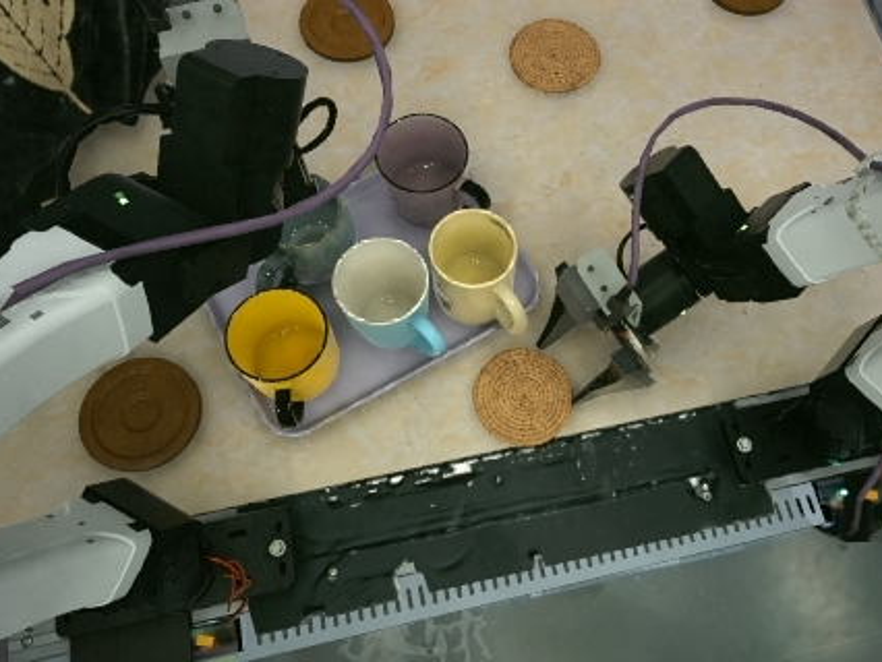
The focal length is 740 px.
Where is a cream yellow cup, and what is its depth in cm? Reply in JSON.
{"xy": [464, 238], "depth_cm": 73.3}
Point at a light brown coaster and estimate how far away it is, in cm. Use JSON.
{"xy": [531, 412], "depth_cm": 71.9}
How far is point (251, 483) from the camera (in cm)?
69.0
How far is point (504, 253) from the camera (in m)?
0.729
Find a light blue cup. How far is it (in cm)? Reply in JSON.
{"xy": [375, 278], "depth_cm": 72.2}
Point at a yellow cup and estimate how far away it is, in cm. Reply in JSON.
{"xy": [272, 325], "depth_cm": 71.9}
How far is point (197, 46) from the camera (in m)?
0.478
